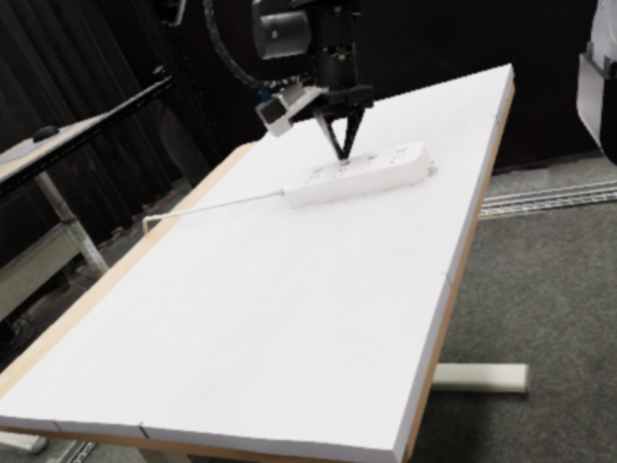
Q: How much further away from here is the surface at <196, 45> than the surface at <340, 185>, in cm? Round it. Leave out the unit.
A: 155
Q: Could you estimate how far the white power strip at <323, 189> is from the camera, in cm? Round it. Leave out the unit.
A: 80
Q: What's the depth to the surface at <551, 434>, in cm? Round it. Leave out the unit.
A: 114
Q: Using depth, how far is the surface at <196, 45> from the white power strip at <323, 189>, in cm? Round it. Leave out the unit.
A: 176
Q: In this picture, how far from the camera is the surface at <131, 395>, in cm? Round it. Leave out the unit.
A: 58
